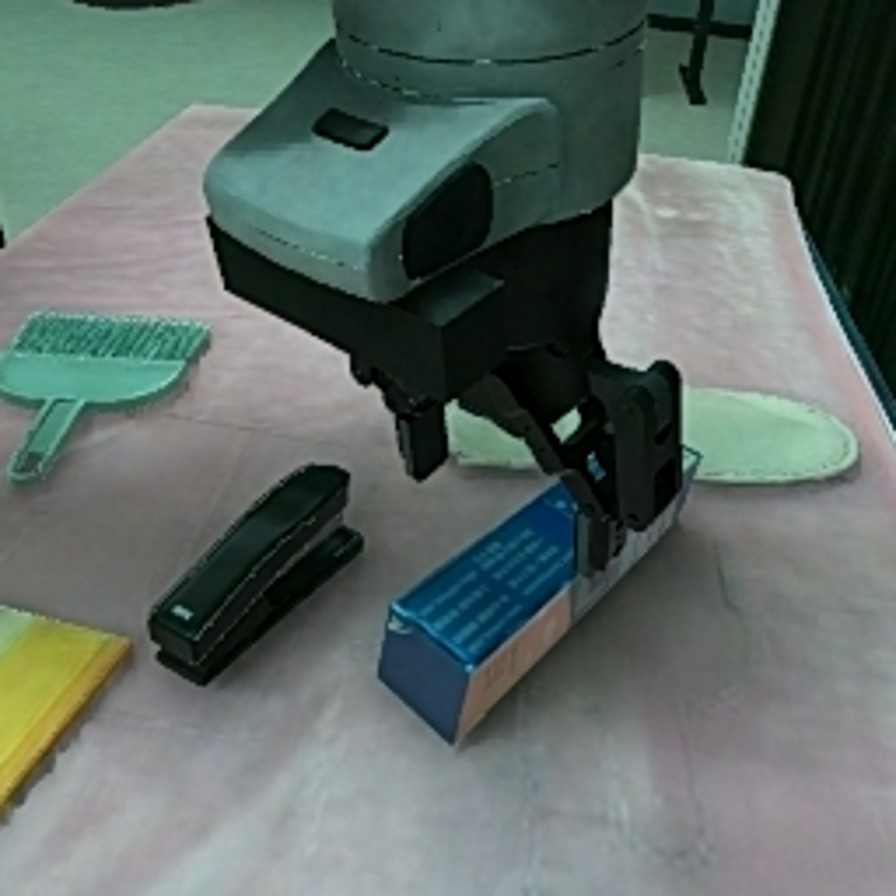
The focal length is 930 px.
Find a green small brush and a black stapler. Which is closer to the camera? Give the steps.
Green small brush: pixel (155, 344), depth ~ 64.8 cm
Black stapler: pixel (232, 575), depth ~ 42.6 cm
Comparison: 42.6 < 64.8
Closer: black stapler
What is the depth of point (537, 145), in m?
0.240
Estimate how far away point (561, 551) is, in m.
0.453
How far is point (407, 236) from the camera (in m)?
0.223
